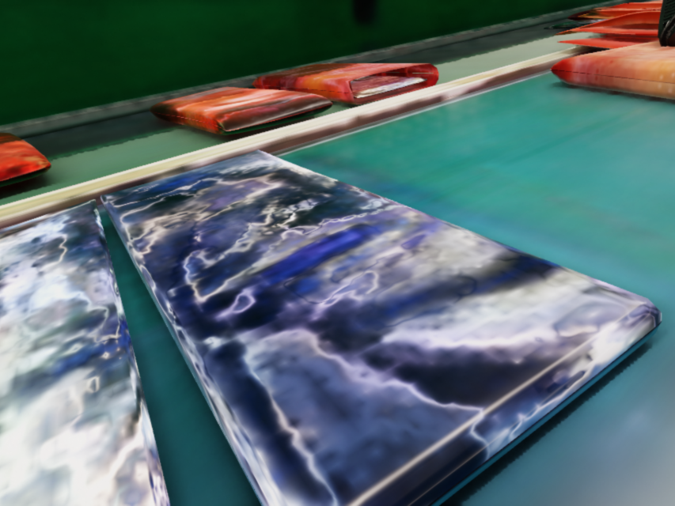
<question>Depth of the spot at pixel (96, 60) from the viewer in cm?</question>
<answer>approx. 52.0 cm</answer>
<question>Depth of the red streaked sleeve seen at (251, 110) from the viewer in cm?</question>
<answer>approx. 31.9 cm</answer>
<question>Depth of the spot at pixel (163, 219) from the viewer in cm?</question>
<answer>approx. 16.1 cm</answer>
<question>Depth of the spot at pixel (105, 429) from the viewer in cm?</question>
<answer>approx. 7.0 cm</answer>
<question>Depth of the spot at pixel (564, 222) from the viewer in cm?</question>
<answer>approx. 14.0 cm</answer>
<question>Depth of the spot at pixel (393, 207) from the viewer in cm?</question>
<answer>approx. 14.3 cm</answer>
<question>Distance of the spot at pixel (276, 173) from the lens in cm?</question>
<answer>approx. 19.3 cm</answer>
